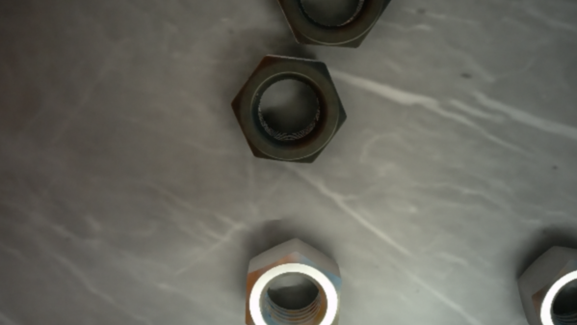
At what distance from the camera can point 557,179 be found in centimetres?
14.4

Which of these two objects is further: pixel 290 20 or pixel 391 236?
pixel 391 236

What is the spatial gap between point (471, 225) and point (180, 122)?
0.080 metres

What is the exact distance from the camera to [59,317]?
15.3cm

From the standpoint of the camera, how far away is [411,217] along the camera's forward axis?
14.6 cm

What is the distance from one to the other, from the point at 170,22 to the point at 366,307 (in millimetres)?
90

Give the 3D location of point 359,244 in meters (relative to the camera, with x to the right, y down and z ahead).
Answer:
(0.019, 0.022, 0.148)

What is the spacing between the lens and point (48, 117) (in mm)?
141

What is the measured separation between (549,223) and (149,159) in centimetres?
10.5

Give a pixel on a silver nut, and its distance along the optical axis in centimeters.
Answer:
(289, 258), 13.7 centimeters

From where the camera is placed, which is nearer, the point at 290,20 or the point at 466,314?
the point at 290,20

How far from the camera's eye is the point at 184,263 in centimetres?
14.9

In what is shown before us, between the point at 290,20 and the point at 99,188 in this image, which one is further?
the point at 99,188

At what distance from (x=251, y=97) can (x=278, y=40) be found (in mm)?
19

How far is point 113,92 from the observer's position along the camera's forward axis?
0.457 ft

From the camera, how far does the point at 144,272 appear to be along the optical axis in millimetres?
150

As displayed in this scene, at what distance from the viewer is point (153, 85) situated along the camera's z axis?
139 mm

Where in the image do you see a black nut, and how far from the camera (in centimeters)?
[296,147], 12.9 centimeters

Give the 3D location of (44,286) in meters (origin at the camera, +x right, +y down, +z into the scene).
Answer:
(-0.065, 0.033, 0.151)
